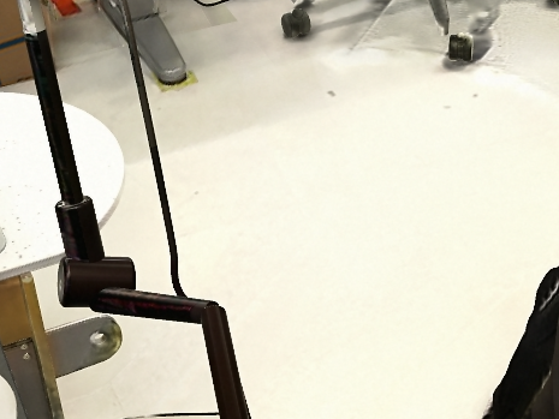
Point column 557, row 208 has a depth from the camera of 2.31 meters.
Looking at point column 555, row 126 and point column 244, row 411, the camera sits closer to point column 244, row 411.
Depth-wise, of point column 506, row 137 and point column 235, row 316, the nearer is point column 235, row 316.
